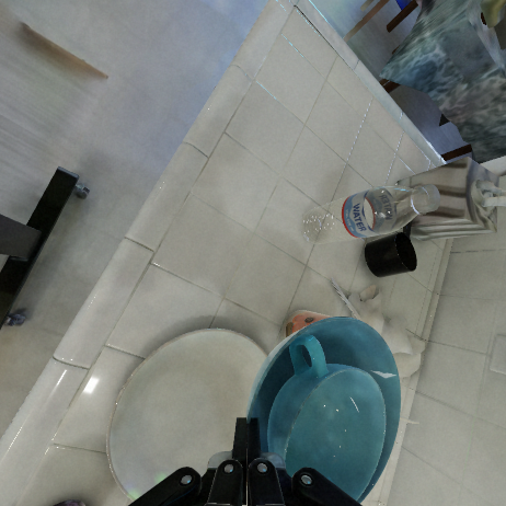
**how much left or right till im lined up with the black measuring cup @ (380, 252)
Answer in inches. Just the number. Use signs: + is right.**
9.2

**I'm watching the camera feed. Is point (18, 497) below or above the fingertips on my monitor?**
below

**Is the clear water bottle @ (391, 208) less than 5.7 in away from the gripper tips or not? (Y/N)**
N

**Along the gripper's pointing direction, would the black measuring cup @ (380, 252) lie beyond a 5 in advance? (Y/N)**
Y

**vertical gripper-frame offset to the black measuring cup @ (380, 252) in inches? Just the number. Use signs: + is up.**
5.5

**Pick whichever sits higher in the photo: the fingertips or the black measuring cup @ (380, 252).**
the black measuring cup @ (380, 252)

